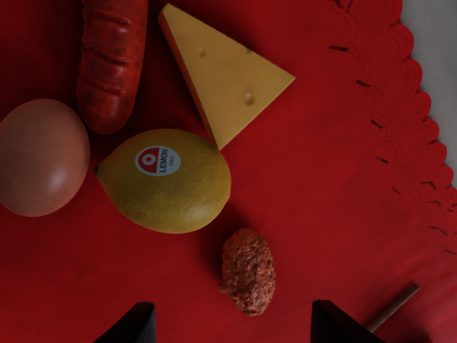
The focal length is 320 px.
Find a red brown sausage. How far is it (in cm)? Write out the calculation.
Position in the image: (105, 8)
Endpoints: (81, 56), (143, 58)
Apparent size = sqrt((143 - 81)**2 + (58 - 56)**2) = 62 px
Actual size ~ 2.6 cm
Distance from the camera = focal length * actual size / apparent size = 320 * 2.6 / 62 = 13.4 cm
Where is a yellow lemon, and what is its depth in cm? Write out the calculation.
Position in the image: (186, 193)
Endpoints: (132, 137), (206, 225)
Apparent size = sqrt((206 - 132)**2 + (225 - 137)**2) = 115 px
Actual size ~ 5.5 cm
Distance from the camera = focal length * actual size / apparent size = 320 * 5.5 / 115 = 15.3 cm
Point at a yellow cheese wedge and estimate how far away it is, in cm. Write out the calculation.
Position in the image: (220, 65)
Endpoints: (160, 11), (258, 115)
Apparent size = sqrt((258 - 160)**2 + (115 - 11)**2) = 143 px
Actual size ~ 6.4 cm
Distance from the camera = focal length * actual size / apparent size = 320 * 6.4 / 143 = 14.3 cm
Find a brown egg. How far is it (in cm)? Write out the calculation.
Position in the image: (37, 148)
Endpoints: (38, 99), (38, 216)
Apparent size = 216 - 99 = 117 px
Actual size ~ 5.3 cm
Distance from the camera = focal length * actual size / apparent size = 320 * 5.3 / 117 = 14.5 cm
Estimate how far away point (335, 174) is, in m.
0.222
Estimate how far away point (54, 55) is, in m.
0.155
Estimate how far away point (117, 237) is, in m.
0.204
